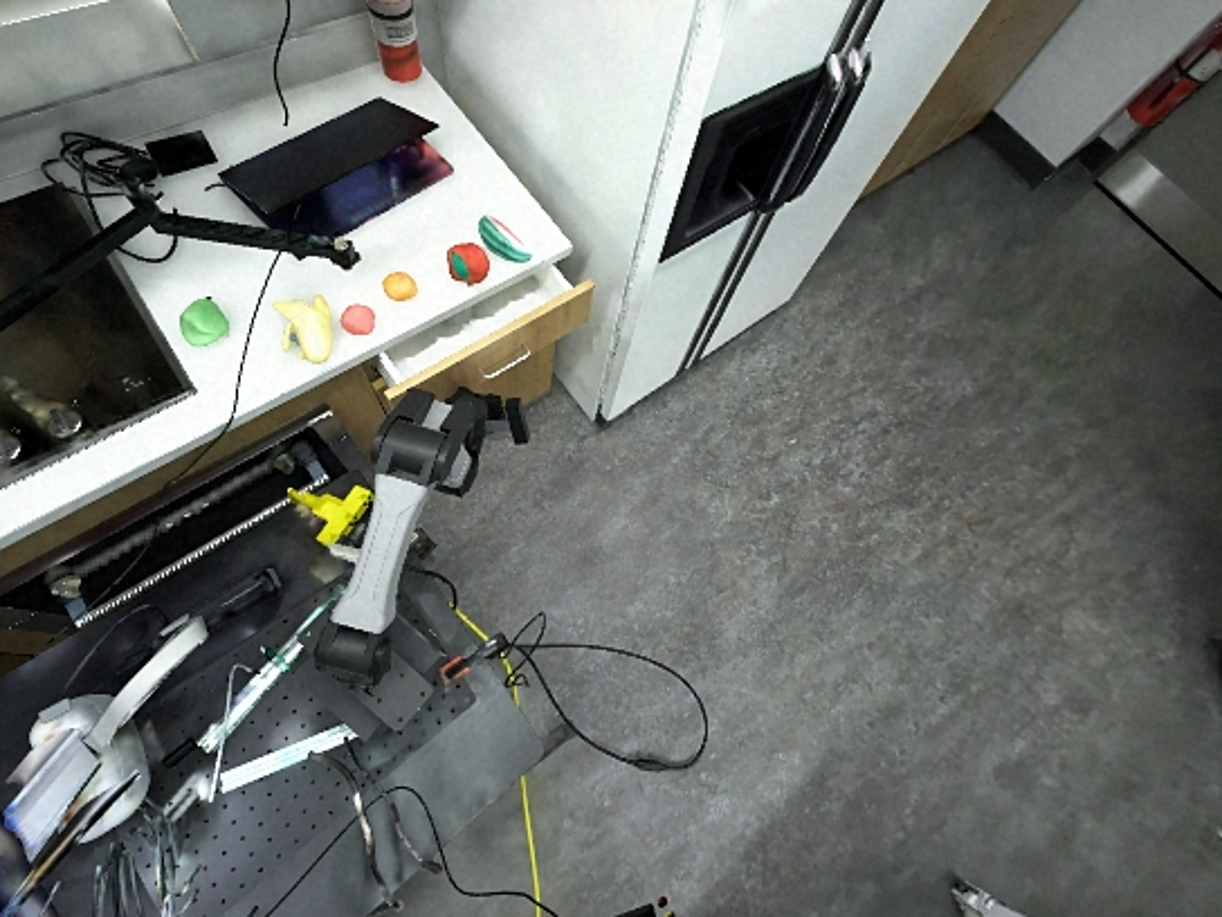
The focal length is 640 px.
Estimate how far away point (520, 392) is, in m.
1.830
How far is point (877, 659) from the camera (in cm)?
195.9
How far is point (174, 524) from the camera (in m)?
1.144
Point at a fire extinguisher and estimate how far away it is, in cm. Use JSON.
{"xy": [396, 52], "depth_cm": 131.8}
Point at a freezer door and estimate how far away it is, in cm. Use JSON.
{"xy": [744, 113], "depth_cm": 99.2}
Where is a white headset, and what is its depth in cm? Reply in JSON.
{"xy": [73, 747], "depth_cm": 82.9}
